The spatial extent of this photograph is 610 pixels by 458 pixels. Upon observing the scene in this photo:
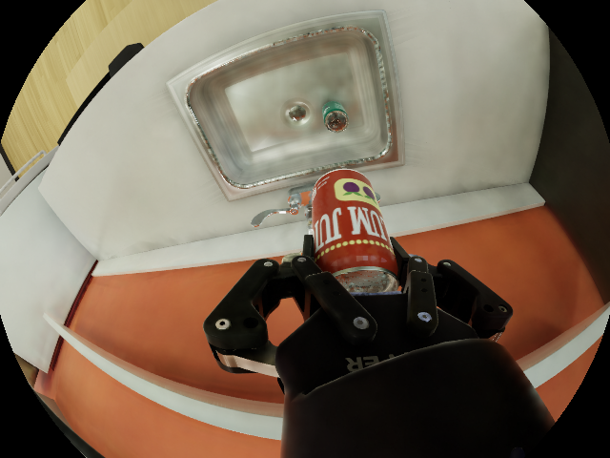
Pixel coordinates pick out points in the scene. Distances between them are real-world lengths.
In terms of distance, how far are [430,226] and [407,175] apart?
0.144 meters

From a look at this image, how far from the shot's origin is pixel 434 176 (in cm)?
50.2

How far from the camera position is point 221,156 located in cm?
51.7

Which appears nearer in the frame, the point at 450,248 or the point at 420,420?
the point at 420,420

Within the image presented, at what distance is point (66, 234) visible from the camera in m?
0.711

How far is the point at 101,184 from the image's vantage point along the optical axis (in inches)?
20.88

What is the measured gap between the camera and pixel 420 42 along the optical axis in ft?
0.910

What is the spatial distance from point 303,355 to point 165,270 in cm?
81.6

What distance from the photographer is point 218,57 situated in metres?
0.319

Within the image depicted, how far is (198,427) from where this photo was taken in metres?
0.290

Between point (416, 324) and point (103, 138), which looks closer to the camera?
point (416, 324)

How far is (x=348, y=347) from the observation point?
2.55 inches

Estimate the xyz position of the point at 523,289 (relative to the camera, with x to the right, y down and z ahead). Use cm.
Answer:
(49.2, 13.6, 30.0)

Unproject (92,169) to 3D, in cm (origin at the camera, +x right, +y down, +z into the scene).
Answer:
(-73.9, -20.7, 48.2)

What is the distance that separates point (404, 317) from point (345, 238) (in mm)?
59

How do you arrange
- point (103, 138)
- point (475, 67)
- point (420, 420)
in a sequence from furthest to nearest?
point (103, 138)
point (475, 67)
point (420, 420)

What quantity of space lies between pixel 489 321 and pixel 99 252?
146.5 cm
